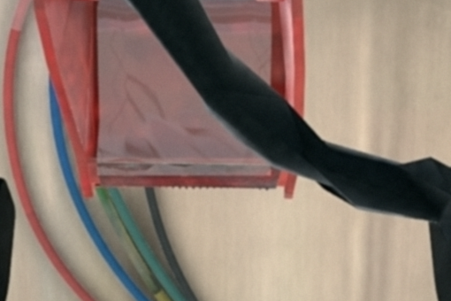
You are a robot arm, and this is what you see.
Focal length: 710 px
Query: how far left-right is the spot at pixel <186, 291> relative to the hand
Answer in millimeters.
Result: Left 20 mm.
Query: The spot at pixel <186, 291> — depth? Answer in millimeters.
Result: 326 mm.
